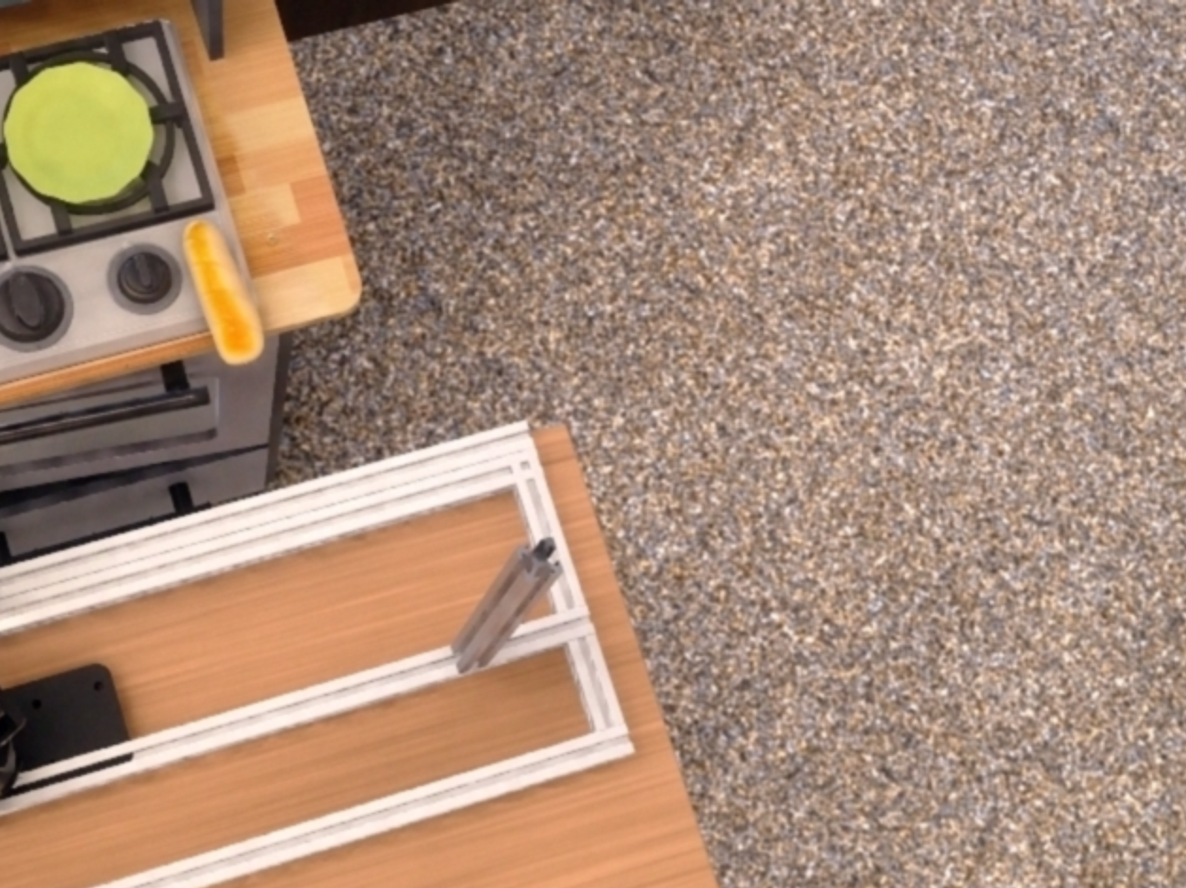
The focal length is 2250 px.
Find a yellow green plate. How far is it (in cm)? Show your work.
Location: (89, 123)
Endpoints: (7, 147), (148, 118)
Span in pixels = sqrt((148 - 7)**2 + (147 - 118)**2) = 144 px
Actual span ~ 9.4 cm
Depth = focal length * actual span / span in pixels = 2250 * 9.4 / 144 = 146.9 cm
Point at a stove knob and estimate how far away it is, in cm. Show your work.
Location: (29, 310)
Endpoints: (2, 281), (52, 332)
Span in pixels = sqrt((52 - 2)**2 + (332 - 281)**2) = 71 px
Actual span ~ 4.7 cm
Depth = focal length * actual span / span in pixels = 2250 * 4.7 / 71 = 148.9 cm
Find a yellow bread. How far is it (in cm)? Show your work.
Location: (208, 268)
Endpoints: (196, 220), (249, 361)
Span in pixels = sqrt((249 - 196)**2 + (361 - 220)**2) = 151 px
Actual span ~ 10.0 cm
Depth = focal length * actual span / span in pixels = 2250 * 10.0 / 151 = 149.0 cm
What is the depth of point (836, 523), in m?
2.092
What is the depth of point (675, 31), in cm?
217.3
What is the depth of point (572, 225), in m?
2.120
